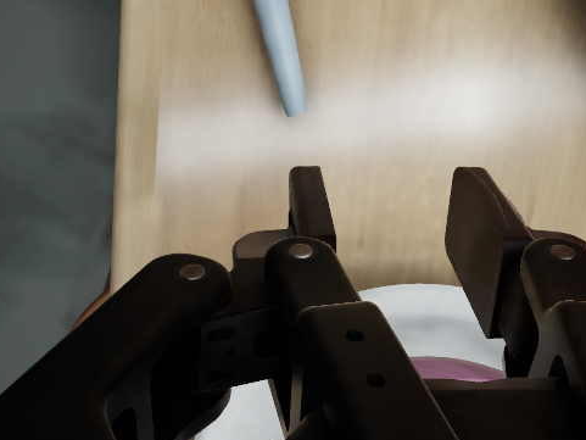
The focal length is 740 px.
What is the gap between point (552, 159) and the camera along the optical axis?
260 millimetres

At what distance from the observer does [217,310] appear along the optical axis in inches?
4.51

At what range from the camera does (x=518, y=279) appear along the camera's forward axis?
130mm

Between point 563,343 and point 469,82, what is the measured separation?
165 mm

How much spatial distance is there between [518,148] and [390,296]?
0.069 meters

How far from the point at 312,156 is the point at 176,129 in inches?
1.85

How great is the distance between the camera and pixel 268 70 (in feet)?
0.799

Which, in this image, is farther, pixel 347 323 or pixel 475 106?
pixel 475 106

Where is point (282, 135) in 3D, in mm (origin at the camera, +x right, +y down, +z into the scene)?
(-4, -29, 250)

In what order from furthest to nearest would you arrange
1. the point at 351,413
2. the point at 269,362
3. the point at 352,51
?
the point at 352,51 → the point at 269,362 → the point at 351,413

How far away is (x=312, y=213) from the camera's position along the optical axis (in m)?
0.141

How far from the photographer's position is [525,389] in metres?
0.098

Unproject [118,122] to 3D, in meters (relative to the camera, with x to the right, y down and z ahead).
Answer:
(-0.060, -0.034, 0.253)

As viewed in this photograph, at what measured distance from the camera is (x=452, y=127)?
0.254m

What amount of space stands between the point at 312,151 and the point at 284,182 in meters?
0.014

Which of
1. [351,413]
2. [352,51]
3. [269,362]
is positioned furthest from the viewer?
[352,51]

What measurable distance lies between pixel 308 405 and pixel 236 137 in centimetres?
15.8

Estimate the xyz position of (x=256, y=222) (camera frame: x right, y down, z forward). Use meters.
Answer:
(-0.013, 0.001, 0.257)

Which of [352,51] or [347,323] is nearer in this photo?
[347,323]

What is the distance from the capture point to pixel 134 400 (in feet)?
0.324

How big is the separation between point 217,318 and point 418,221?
15.9 cm

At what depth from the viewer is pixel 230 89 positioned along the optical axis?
0.244 m
